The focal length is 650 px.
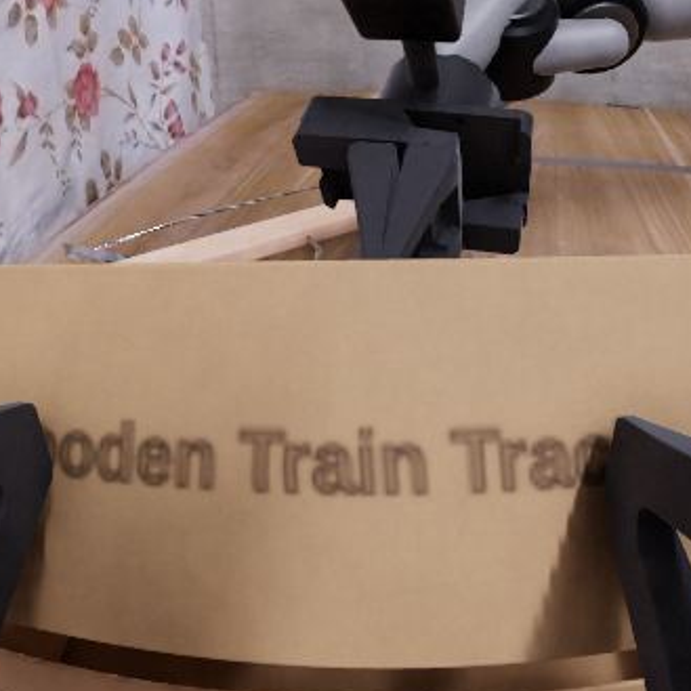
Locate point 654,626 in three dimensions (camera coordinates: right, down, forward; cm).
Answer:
(3.8, 3.8, 7.2)

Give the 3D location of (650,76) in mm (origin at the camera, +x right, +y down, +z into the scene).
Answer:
(372, -320, 678)

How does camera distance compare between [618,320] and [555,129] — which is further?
[555,129]

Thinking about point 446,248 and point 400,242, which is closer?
point 400,242

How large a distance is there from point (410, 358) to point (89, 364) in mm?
53

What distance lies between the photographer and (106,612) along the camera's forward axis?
10.0cm

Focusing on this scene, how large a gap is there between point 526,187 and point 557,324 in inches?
7.98

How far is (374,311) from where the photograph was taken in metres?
0.10

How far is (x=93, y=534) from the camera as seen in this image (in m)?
0.10

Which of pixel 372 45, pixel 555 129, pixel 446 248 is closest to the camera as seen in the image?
pixel 446 248

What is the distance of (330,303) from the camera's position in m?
0.10

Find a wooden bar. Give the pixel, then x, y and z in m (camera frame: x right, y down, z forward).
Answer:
[326, 227], at (-0.013, -0.081, 0.443)

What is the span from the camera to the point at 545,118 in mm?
669

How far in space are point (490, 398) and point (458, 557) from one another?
0.083 ft

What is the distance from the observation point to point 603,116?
2.208ft

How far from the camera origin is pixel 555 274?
9.7cm

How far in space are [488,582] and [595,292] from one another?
0.159 ft

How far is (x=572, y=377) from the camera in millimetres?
96
